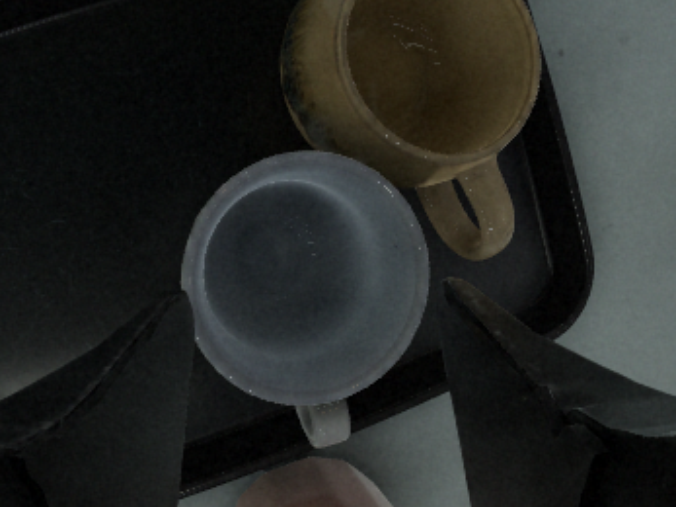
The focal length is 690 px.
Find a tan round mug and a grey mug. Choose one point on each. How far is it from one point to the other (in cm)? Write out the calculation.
Tan round mug: pixel (447, 20), depth ~ 31.6 cm
Grey mug: pixel (306, 258), depth ~ 30.2 cm
Gap in the image plane ~ 13.0 cm
Depth gap = 31.6 - 30.2 = 1.4 cm
Total distance = sqrt(gap in the image plane**2 + depth gap**2) = sqrt(13.0**2 + 1.4**2) = 13.1 cm
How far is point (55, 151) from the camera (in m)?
0.296
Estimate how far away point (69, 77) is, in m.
0.296
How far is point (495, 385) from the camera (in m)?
0.103
